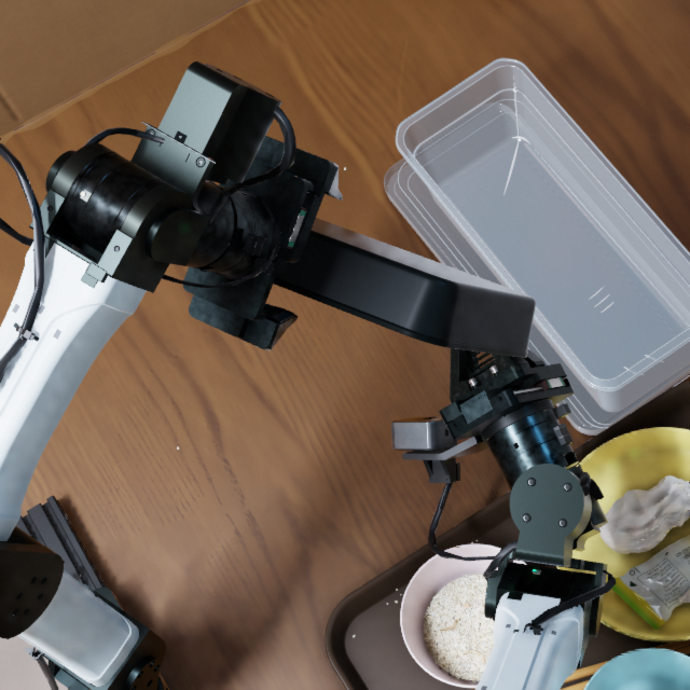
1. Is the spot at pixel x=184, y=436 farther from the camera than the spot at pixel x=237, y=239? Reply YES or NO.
YES.
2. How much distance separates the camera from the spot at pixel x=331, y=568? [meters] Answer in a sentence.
The depth is 1.6 metres.
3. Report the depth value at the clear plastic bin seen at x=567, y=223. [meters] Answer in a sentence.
It's roughly 1.7 metres from the lens.
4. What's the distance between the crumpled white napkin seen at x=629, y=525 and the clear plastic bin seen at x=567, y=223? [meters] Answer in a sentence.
That's roughly 0.3 metres.
